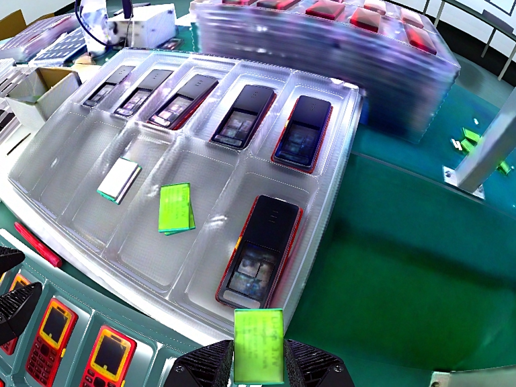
Prompt: Still short of the red phone at (107,352) after the jaws advance 110 mm straight ahead?
Response: no

Prompt: Horizontal alignment with the red phone at (107,352) requires moving which way, left or right?
Response: left

Prompt: Quick one: in the hand's frame, is the red phone at (107,352) up or down from the tool line, and how far? Answer in mm. Digits only. Use signs: + is up.
Response: -69

